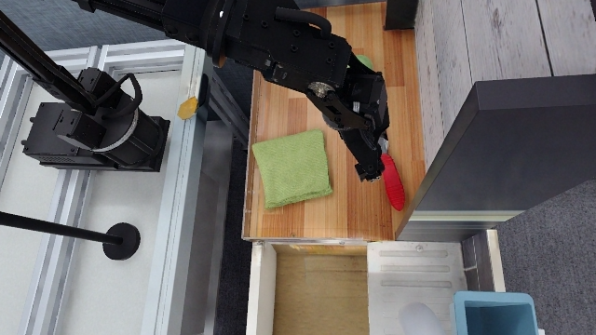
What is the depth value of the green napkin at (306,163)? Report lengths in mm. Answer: 511
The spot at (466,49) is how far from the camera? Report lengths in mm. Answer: 292
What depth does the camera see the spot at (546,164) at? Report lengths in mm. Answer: 178
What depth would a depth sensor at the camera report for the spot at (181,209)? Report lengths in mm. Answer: 535
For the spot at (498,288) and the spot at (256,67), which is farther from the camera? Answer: spot at (498,288)
